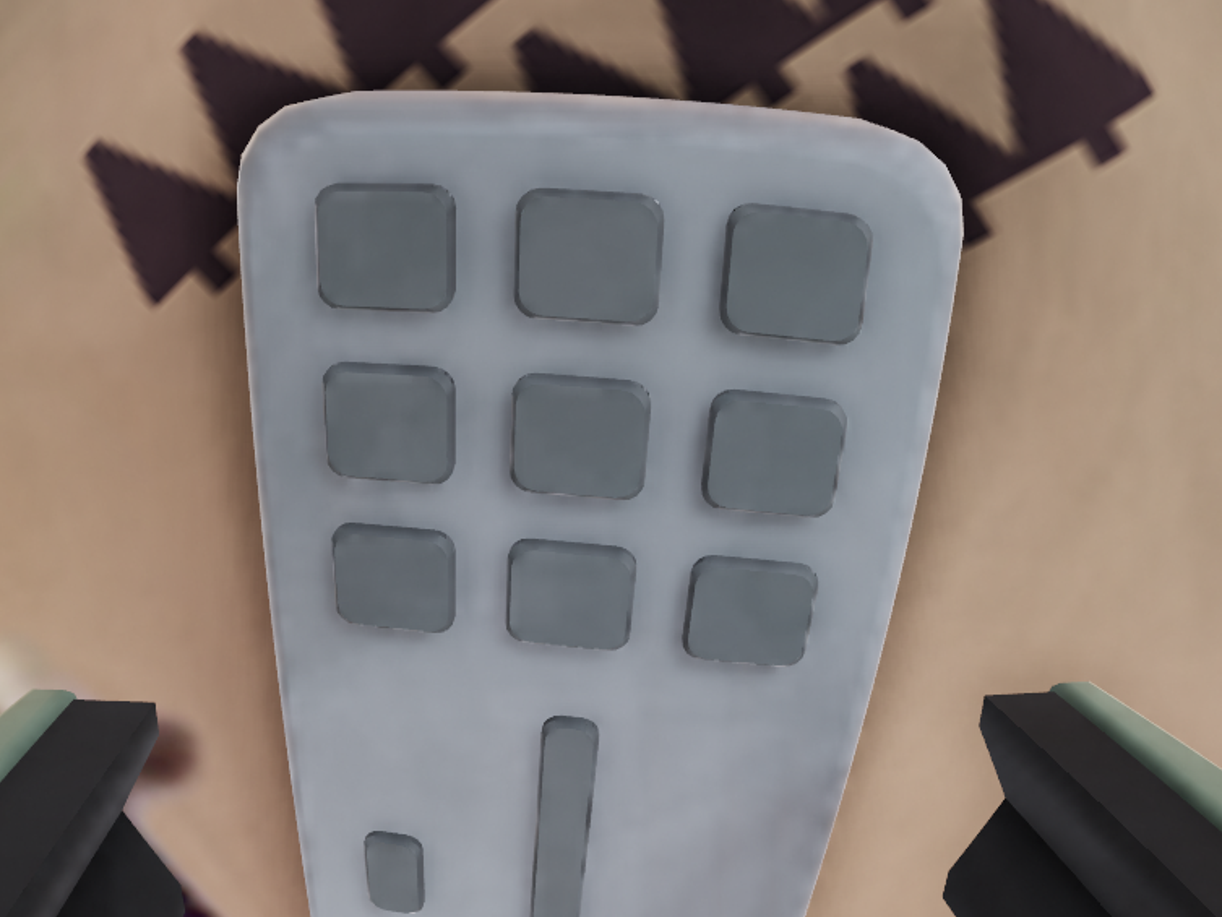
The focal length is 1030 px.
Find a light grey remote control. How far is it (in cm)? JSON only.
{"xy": [450, 357], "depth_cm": 8.7}
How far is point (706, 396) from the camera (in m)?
0.085
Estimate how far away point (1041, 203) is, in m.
0.090
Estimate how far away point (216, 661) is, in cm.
13.5
